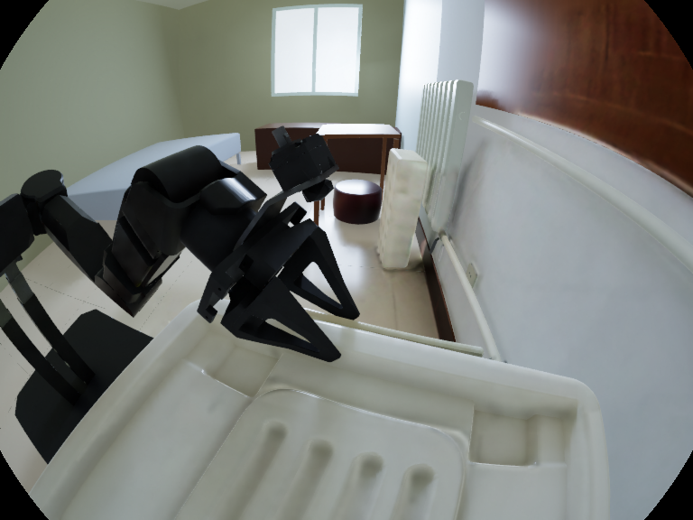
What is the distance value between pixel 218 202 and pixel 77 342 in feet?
3.614

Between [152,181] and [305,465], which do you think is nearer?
[305,465]

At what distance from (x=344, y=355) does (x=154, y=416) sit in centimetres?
15.7

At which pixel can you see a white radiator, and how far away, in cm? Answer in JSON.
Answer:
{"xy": [437, 134], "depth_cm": 105.6}

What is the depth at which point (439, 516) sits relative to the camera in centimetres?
9.4

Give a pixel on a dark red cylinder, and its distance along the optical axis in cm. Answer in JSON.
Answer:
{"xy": [364, 199], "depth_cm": 177.9}

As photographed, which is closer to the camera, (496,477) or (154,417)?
(496,477)

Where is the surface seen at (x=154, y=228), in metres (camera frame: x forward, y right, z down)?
(0.165, -0.141, -0.023)

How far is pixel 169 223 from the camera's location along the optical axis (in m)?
0.156

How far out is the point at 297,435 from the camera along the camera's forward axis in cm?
14.2

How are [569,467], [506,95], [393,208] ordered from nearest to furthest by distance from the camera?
[569,467]
[506,95]
[393,208]

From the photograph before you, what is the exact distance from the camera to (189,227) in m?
0.165

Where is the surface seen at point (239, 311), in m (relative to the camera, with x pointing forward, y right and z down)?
(0.163, -0.068, 0.033)

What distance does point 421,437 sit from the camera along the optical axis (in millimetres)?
138

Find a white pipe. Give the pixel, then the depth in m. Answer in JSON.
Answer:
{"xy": [651, 222], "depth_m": 0.178}

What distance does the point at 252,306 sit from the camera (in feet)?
0.503

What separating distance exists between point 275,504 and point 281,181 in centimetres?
17.9

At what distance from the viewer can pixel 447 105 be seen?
89.6 cm

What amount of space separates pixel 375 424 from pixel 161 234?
0.195m

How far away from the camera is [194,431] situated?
141 millimetres
